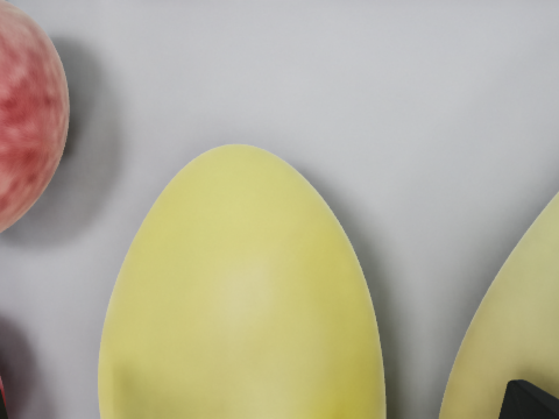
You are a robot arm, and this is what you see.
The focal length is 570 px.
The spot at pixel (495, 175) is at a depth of 15.9 centimetres.
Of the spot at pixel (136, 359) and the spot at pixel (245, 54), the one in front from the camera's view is the spot at pixel (136, 359).
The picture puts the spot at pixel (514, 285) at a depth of 12.8 centimetres.
